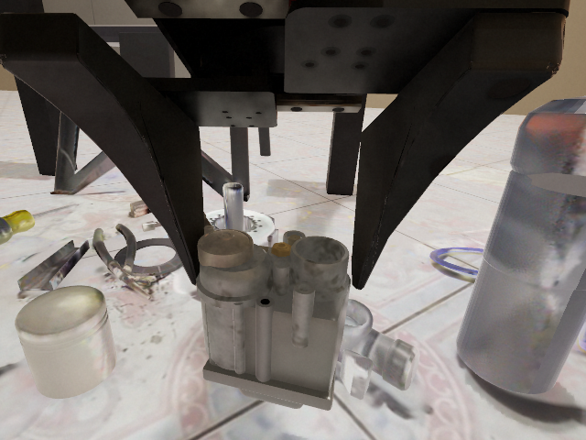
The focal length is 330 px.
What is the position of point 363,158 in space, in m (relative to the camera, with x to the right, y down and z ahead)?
(0.034, -0.030, 0.164)

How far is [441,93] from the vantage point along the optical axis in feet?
0.279

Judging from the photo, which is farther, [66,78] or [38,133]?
[38,133]

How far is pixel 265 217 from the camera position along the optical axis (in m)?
0.390

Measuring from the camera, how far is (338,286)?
151 millimetres

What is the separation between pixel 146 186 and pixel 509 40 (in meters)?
0.111

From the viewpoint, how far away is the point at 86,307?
0.782ft

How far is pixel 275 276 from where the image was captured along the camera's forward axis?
14.9cm

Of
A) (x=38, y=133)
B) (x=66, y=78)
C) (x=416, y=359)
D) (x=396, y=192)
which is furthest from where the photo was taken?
(x=38, y=133)

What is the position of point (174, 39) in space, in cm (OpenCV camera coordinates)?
(-3.9, -5.9, 10.7)

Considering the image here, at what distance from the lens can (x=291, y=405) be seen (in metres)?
0.177

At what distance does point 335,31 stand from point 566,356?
0.305 m

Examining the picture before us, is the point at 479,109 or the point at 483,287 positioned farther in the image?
the point at 483,287

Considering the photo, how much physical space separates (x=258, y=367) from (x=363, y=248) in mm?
74

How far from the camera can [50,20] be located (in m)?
0.069

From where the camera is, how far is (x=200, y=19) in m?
0.108

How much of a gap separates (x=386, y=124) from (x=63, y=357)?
0.255m
